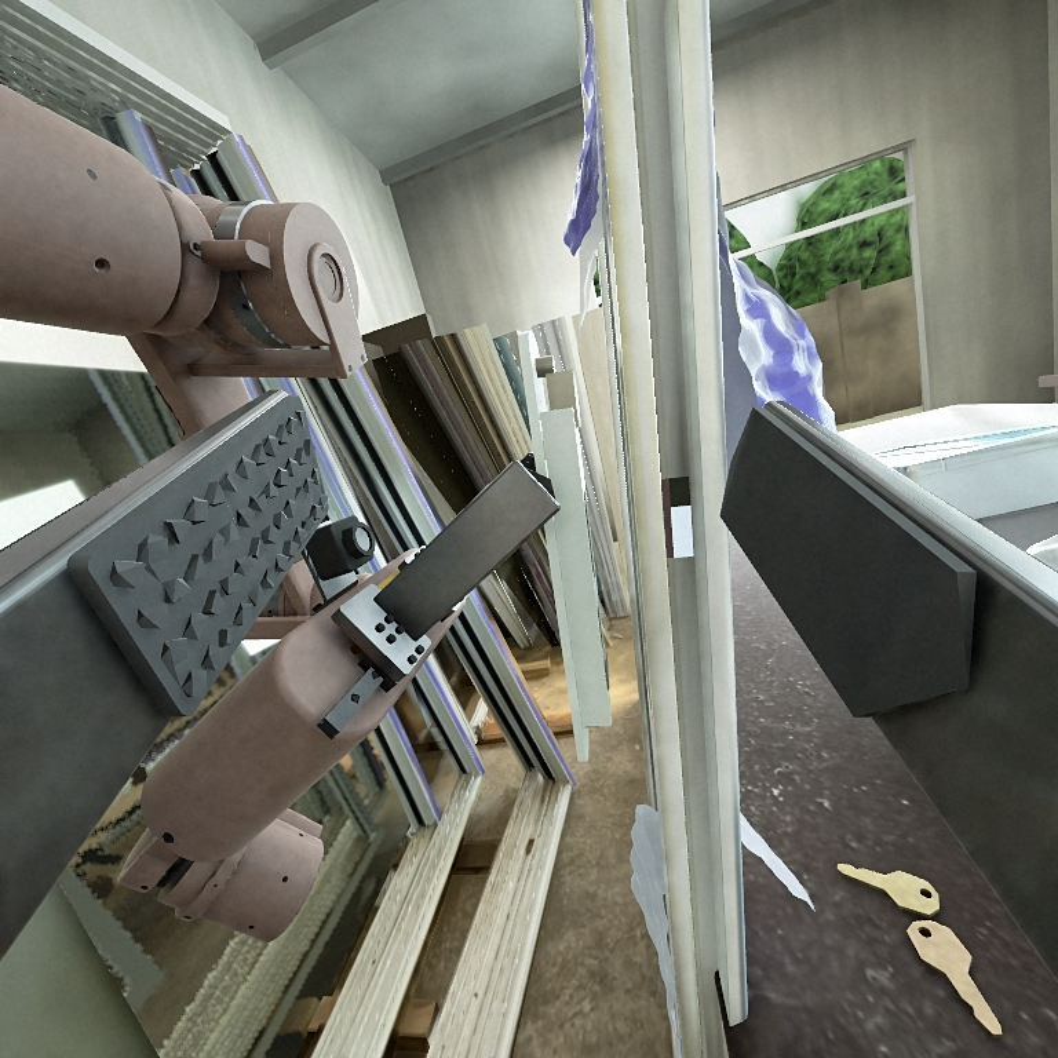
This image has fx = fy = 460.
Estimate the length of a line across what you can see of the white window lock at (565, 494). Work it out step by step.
True span ≈ 16.3 cm
Endpoints: (546, 355), (599, 727)
Span in the image = √((599 − 546)² + (727 − 355)²) = 376 px
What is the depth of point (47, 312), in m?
0.207
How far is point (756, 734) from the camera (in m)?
0.375
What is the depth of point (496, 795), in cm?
156.4
